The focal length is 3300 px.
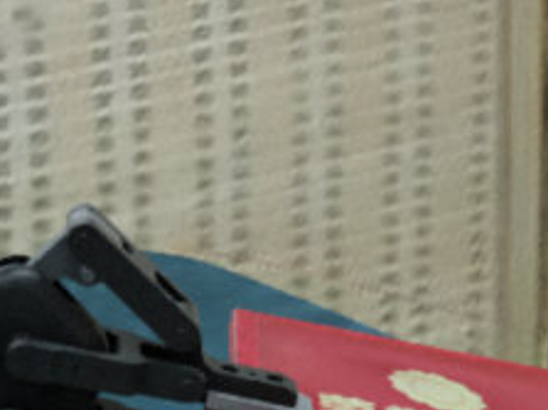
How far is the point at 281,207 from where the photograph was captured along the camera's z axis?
5.985ft

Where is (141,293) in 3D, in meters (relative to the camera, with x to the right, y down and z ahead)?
(-0.045, 0.030, 1.118)

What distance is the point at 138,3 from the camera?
1745mm

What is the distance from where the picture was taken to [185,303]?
1138mm

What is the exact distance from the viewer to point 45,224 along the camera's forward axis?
174.5 cm

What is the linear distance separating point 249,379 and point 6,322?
0.086m

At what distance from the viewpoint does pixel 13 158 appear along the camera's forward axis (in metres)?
1.725

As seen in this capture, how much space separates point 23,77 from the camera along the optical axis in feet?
5.636

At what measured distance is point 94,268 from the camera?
3.655 ft

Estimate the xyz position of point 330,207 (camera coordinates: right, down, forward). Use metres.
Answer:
(0.032, 0.001, 1.842)

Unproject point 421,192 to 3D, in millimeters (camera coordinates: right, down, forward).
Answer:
(84, -7, 1875)

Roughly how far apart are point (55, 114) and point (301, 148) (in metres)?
0.158

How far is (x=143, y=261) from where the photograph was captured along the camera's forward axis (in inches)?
44.49

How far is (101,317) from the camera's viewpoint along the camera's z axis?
1.594 m
